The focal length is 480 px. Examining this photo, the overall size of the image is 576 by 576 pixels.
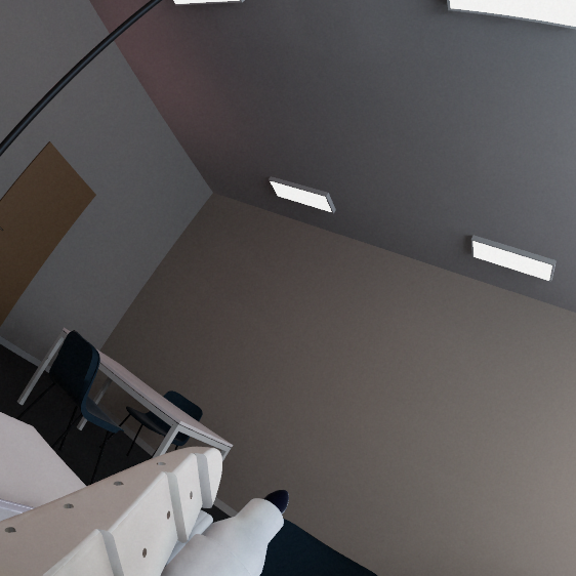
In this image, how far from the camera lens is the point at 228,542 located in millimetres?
78

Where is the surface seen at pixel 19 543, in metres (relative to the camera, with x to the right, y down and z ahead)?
(-0.033, 0.031, 0.047)

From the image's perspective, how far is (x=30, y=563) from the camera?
4.3cm

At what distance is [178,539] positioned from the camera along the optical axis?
75mm

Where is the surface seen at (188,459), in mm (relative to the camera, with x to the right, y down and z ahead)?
(-18, 30, 80)

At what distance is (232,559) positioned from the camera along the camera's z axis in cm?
7.4

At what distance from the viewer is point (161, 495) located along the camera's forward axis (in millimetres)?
70

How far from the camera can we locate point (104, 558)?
0.053 meters

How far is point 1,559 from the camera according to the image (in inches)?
1.68

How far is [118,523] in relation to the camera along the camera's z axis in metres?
0.056

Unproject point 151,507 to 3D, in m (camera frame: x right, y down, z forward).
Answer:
(-0.021, 0.033, 0.066)

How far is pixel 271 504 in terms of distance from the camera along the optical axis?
91mm
